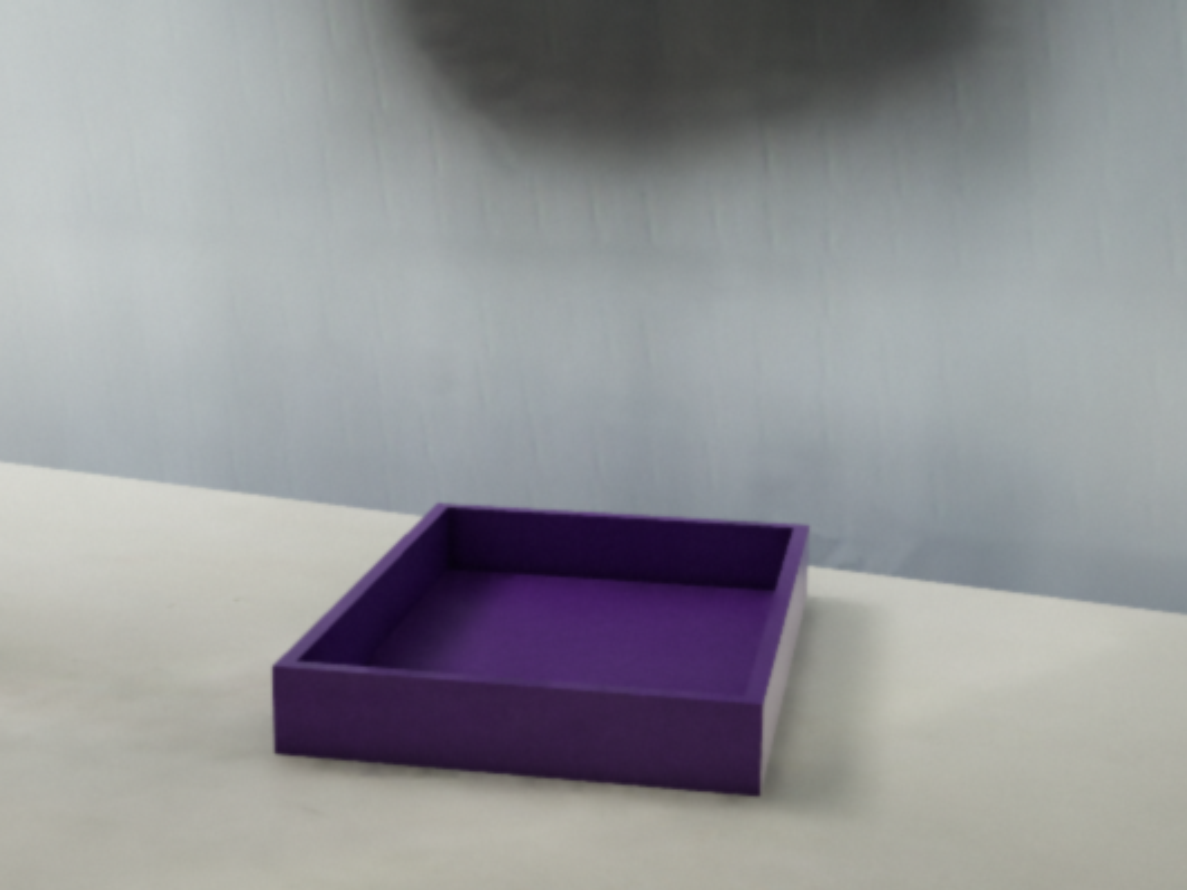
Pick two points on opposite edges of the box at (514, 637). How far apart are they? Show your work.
Actual size: about 20.8 cm
Endpoints: (315, 621), (791, 661)
Size in pixels = sqrt((791 - 315)^2 + (661 - 621)^2) = 478 px
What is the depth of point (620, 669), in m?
0.912
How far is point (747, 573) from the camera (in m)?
1.036
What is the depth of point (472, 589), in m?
1.037
